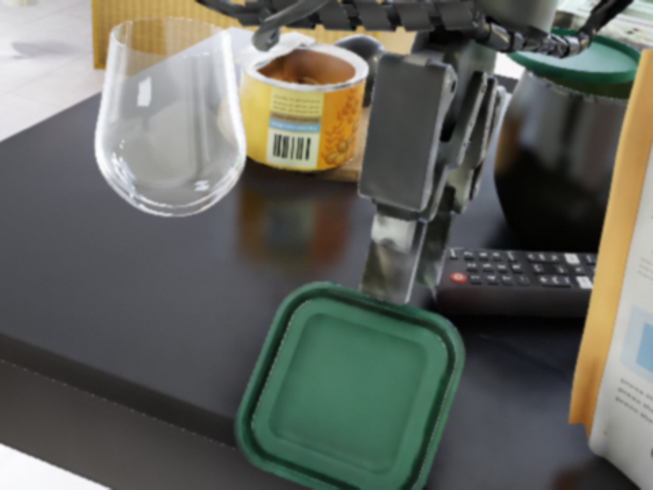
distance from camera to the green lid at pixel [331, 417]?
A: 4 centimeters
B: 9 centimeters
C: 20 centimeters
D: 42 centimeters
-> D
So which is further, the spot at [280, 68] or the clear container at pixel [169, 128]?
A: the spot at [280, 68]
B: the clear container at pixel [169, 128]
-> A
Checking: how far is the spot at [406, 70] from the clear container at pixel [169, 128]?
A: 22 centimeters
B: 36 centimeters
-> A
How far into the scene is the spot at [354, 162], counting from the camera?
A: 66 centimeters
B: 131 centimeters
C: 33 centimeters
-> A
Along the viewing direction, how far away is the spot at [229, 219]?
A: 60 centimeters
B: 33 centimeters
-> A
